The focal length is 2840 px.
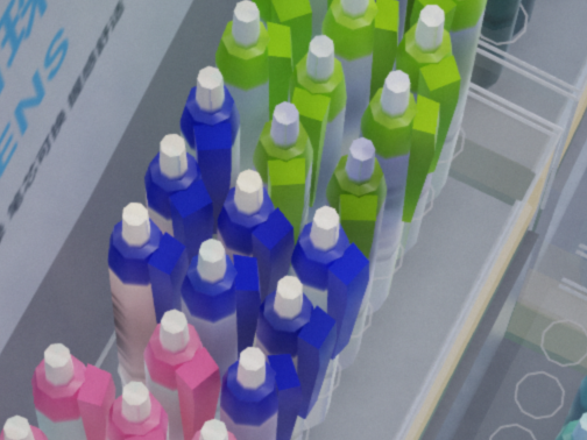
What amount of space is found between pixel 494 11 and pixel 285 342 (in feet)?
0.42

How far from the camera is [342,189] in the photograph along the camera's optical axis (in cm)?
56.1

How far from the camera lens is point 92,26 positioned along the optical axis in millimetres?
542

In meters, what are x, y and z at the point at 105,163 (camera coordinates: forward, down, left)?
(0.581, -0.012, 0.038)

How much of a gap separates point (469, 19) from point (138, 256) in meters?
0.09

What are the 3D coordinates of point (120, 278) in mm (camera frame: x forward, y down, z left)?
(565, 12, 34)

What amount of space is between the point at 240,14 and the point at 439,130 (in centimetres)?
5.9

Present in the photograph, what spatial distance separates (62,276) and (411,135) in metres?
0.08

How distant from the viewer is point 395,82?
1.820 feet

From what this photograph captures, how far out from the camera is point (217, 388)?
559 mm

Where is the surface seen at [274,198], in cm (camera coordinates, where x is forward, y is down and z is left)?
(56.9, -0.4, 0.4)

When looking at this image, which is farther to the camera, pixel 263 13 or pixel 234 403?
pixel 263 13

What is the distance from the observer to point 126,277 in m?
0.56

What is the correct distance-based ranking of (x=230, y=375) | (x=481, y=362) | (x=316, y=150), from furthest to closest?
(x=481, y=362) > (x=316, y=150) > (x=230, y=375)

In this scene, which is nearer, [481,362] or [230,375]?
[230,375]

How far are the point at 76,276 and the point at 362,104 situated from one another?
0.07 metres

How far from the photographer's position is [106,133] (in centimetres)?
57.4

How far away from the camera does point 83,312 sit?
2.001ft

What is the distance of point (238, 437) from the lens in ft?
1.85

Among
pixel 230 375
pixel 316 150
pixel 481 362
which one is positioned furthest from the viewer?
pixel 481 362

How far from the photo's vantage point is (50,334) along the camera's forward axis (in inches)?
23.41

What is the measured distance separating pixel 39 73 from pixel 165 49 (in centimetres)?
6.9

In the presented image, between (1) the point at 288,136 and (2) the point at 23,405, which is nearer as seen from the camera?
(1) the point at 288,136
